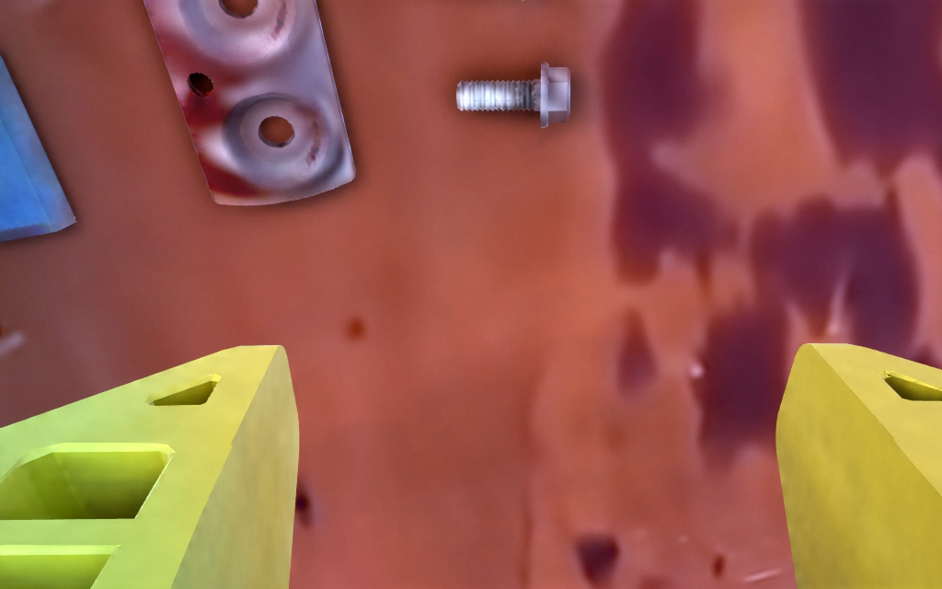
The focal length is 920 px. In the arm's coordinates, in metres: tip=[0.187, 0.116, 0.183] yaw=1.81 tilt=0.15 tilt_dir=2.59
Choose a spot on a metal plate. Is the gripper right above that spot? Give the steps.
Metal plate: pixel (237, 57)
Going straight down, the gripper lands at: (451, 24)
Error right in the image ≈ -0.040 m
Error up in the image ≈ -0.003 m
Image right, in the arm's axes = (cos(yaw), sin(yaw)) = (cos(1.81), sin(1.81)) = (-0.237, 0.972)
Image up, in the arm's axes = (-sin(yaw), cos(yaw)) = (-0.972, -0.237)
Move = error right × image right + error up × image up = -0.040 × (-0.237, 0.972) + (-0.003) × (-0.972, -0.237) = (0.012, -0.038) m
New position = tip + move = (0.187, 0.116) + (0.012, -0.038) = (0.199, 0.078) m
Length of the move = √(0.012² + (-0.038)²) = 0.040 m
Lined up (within 0.02 m)? 0.040 ≥ 0.02, so no
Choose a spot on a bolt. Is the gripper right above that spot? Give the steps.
Bolt: pixel (557, 103)
Going straight down, the gripper lands at: (451, 24)
Error right in the image ≈ 0.019 m
Error up in the image ≈ -0.013 m
Image right, in the arm's axes = (cos(yaw), sin(yaw)) = (cos(1.81), sin(1.81)) = (-0.237, 0.972)
Image up, in the arm's axes = (-sin(yaw), cos(yaw)) = (-0.972, -0.237)
Move = error right × image right + error up × image up = 0.019 × (-0.237, 0.972) + (-0.013) × (-0.972, -0.237) = (0.008, 0.022) m
New position = tip + move = (0.187, 0.116) + (0.008, 0.022) = (0.195, 0.138) m
Length of the move = √(0.008² + 0.022²) = 0.023 m
Lined up (within 0.02 m)? 0.023 ≥ 0.02, so no
